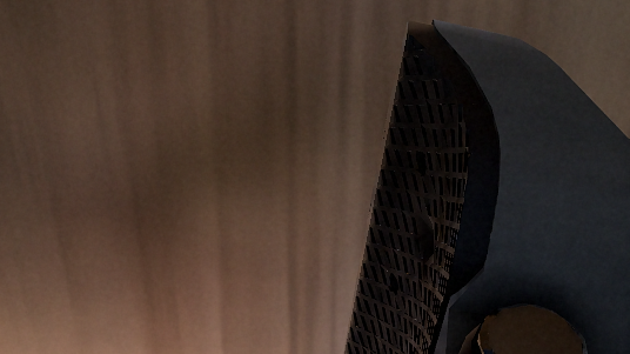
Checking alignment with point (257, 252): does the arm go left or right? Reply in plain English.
It's right for point (257, 252).
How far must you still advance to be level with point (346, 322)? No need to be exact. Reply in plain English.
9 cm along the approach axis.
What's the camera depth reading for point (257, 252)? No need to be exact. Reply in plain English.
30 cm, roughly.
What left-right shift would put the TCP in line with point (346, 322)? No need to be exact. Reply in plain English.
Should be 5 cm right.
